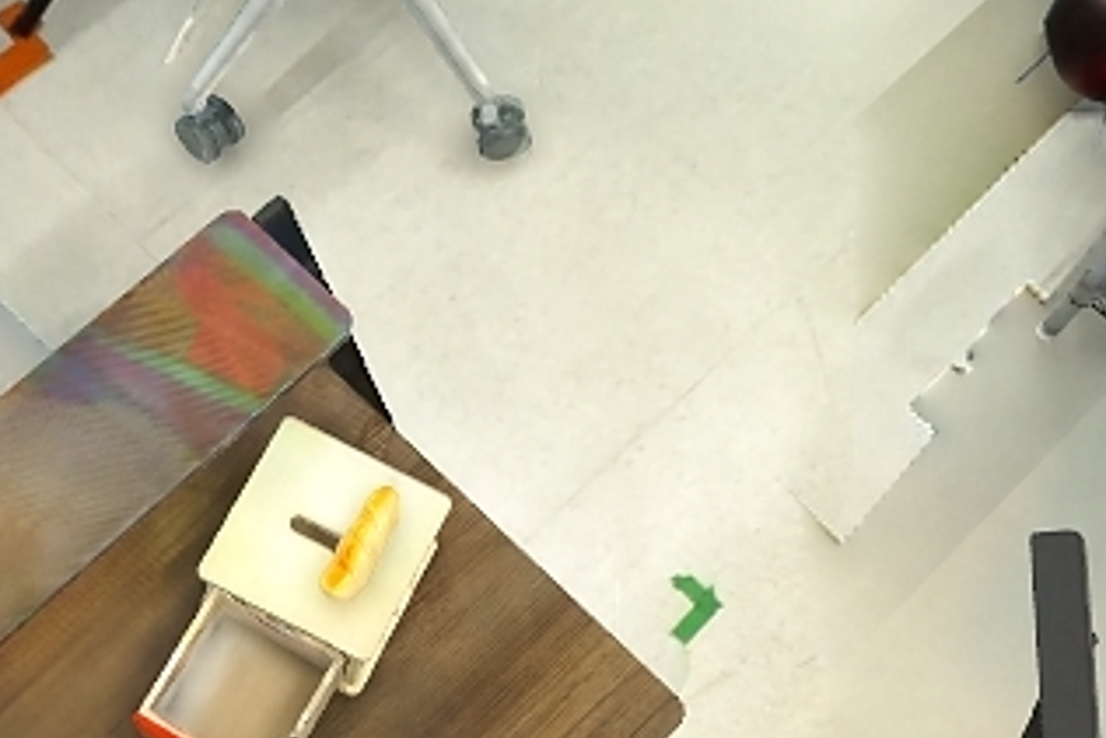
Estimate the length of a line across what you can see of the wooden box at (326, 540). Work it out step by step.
Actual size ≈ 14.9 cm
Opposite edges: (283, 622), (371, 458)
Apparent size = √((371 - 283)² + (622 - 458)²) = 186 px
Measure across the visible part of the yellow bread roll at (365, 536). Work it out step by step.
Actual size ≈ 10.0 cm
Opposite edges: (333, 601), (390, 486)
Apparent size = √((390 - 333)² + (601 - 486)²) = 128 px
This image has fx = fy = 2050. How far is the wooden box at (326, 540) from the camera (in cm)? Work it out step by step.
Depth = focal length · actual size / apparent size = 2050 · 14.9 / 186 = 164.2 cm
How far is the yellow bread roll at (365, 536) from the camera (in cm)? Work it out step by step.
Depth = focal length · actual size / apparent size = 2050 · 10.0 / 128 = 160.2 cm
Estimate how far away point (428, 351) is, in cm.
254.1
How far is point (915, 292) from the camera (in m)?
2.627
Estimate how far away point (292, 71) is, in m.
2.669
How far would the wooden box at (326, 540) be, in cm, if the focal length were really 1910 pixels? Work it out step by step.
Depth = focal length · actual size / apparent size = 1910 · 14.9 / 186 = 153.0 cm
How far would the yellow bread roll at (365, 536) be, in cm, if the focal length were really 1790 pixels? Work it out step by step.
Depth = focal length · actual size / apparent size = 1790 · 10.0 / 128 = 139.8 cm
